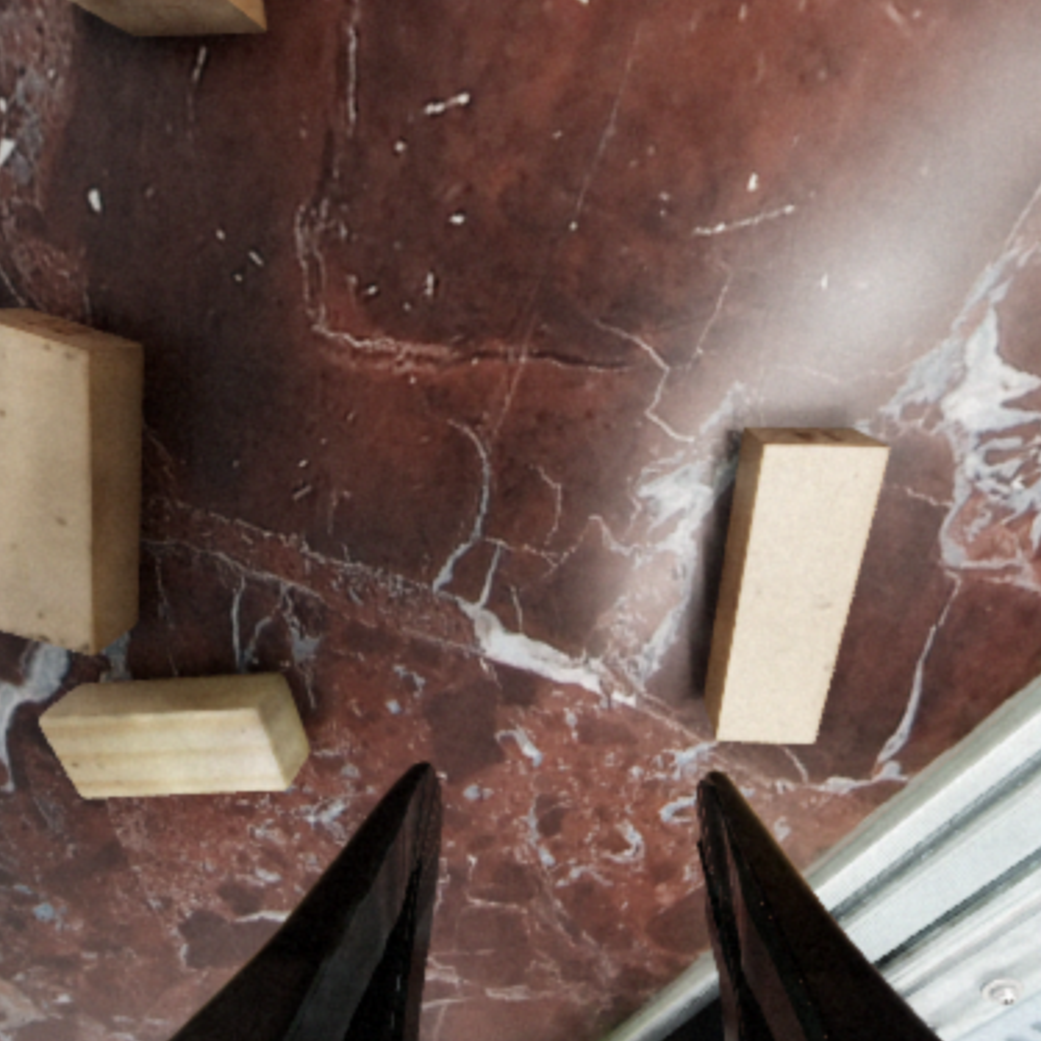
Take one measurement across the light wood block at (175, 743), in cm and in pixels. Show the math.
True span ≈ 3.1 cm
Edges: (171, 677), (178, 793)
Span in pixels = √((178 − 171)² + (793 − 677)²) = 116 px
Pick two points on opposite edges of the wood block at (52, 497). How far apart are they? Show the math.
True span ≈ 7.6 cm
Edges: (52, 316), (52, 646)
Span in pixels = 646 − 316 = 330 px
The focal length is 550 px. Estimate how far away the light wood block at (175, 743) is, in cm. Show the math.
Depth = focal length × true span / span in pixels = 550 × 3.1 / 116 = 14.7 cm
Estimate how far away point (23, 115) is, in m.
0.102
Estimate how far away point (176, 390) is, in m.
0.120
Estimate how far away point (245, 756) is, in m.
0.141
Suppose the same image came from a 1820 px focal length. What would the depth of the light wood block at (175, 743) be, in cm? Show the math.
Depth = focal length × true span / span in pixels = 1820 × 3.1 / 116 = 48.6 cm
